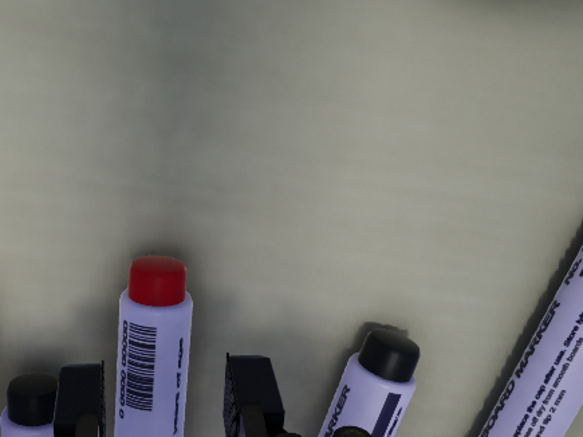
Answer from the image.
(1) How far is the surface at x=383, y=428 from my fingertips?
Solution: 61 mm
